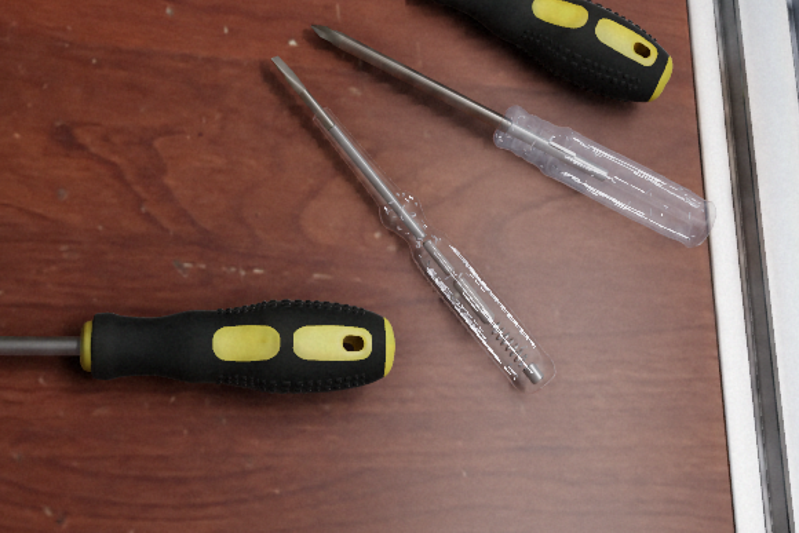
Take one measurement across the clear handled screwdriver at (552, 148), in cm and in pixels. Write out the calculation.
True size ≈ 14.2 cm
Endpoints: (311, 24), (710, 230)
Apparent size = √((710 − 311)² + (230 − 24)²) = 449 px
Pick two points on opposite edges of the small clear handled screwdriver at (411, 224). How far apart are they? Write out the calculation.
True size ≈ 13.0 cm
Endpoints: (274, 57), (544, 386)
Apparent size = √((544 − 274)² + (386 − 57)²) = 426 px
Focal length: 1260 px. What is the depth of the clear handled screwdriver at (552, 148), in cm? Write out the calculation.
Depth = focal length × true size ÷ apparent size = 1260 × 14.2 ÷ 449 = 39.8 cm
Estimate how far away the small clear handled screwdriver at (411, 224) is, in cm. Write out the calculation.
Depth = focal length × true size ÷ apparent size = 1260 × 13.0 ÷ 426 = 38.5 cm
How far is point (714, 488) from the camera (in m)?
0.391
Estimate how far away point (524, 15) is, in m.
0.407
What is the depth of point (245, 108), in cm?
39.1
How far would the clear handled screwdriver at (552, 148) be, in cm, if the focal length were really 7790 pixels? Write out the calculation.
Depth = focal length × true size ÷ apparent size = 7790 × 14.2 ÷ 449 = 246.4 cm
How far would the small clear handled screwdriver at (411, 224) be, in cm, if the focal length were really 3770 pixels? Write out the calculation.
Depth = focal length × true size ÷ apparent size = 3770 × 13.0 ÷ 426 = 115.0 cm
